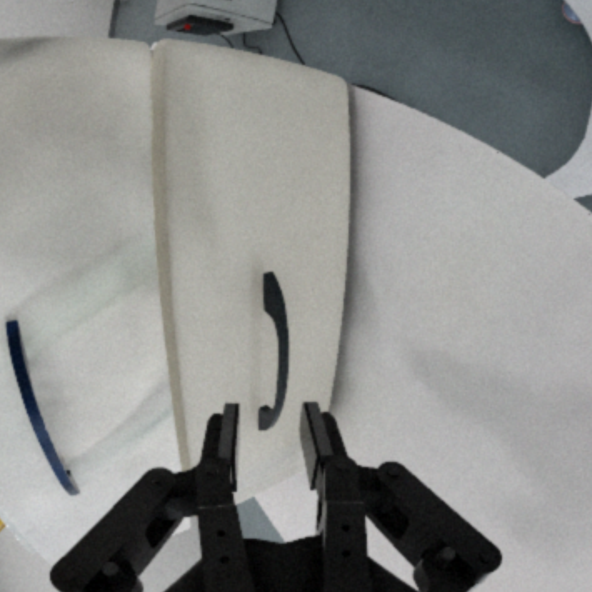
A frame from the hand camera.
- lateral/vertical alignment correction for point (x=104, y=377)
[millimetres]
- Left 90 mm; up 5 mm
- Is point (x=381, y=381) leftwards compared to the claw?
- No
- My fingers need to get to point (x=504, y=265). Left or right, up or down, forward or back, by how much each? [millimetres]
- Right 144 mm; up 66 mm; forward 41 mm
- Looking at this photo, what's the depth of point (x=381, y=381)? [millimetres]
- Approximately 263 mm
- What is the depth value of point (x=104, y=377)? [millimetres]
- Approximately 170 mm
